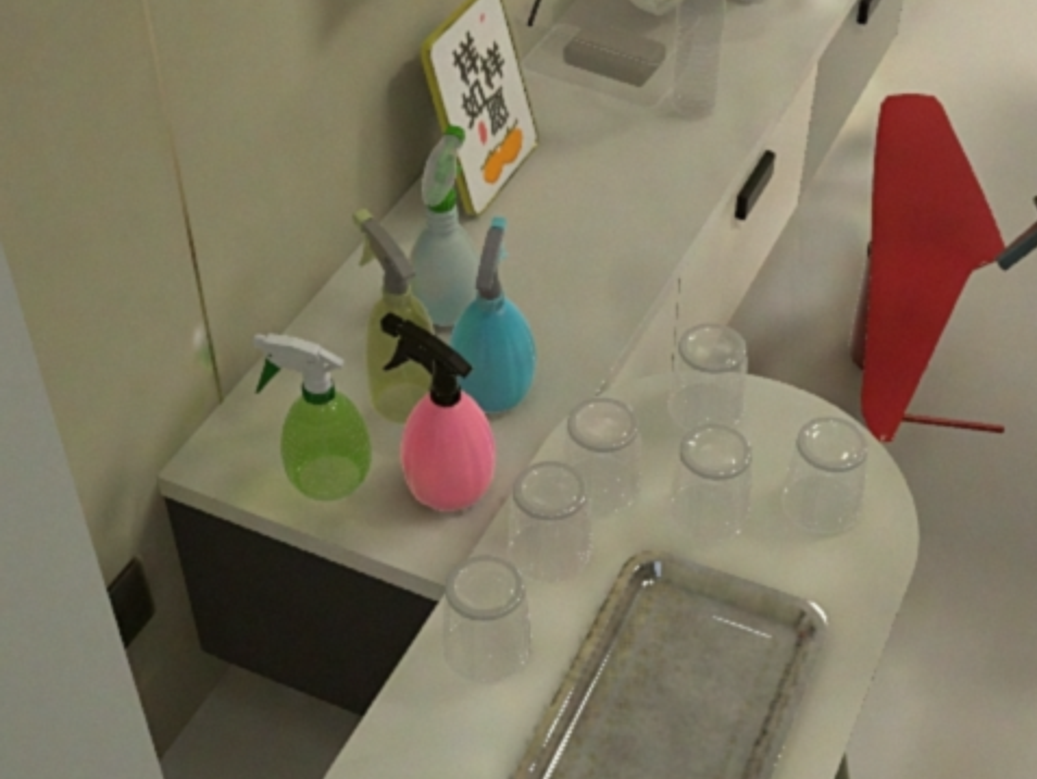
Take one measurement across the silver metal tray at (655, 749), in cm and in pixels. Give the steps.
Physical span ≈ 20.4 cm
Edges: (570, 667), (782, 750)
Apparent span = √((782 - 570)² + (750 - 667)²) = 228 px
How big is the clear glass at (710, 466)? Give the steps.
Physical span ≈ 11.5 cm
Edges: (710, 424), (710, 541)
Apparent span = 541 - 424 = 117 px
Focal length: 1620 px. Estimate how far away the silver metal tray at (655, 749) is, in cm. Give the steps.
Distance from the camera = focal length × physical span / apparent span = 1620 × 20.4 / 228 = 144.9 cm
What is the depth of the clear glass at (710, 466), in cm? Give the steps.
Distance from the camera = focal length × physical span / apparent span = 1620 × 11.5 / 117 = 159.2 cm
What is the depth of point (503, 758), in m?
1.410
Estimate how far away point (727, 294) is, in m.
2.230
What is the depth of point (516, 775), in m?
1.381
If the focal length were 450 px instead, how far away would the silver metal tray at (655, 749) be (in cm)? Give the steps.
Distance from the camera = focal length × physical span / apparent span = 450 × 20.4 / 228 = 40.3 cm
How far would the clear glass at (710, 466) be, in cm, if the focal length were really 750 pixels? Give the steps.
Distance from the camera = focal length × physical span / apparent span = 750 × 11.5 / 117 = 73.7 cm
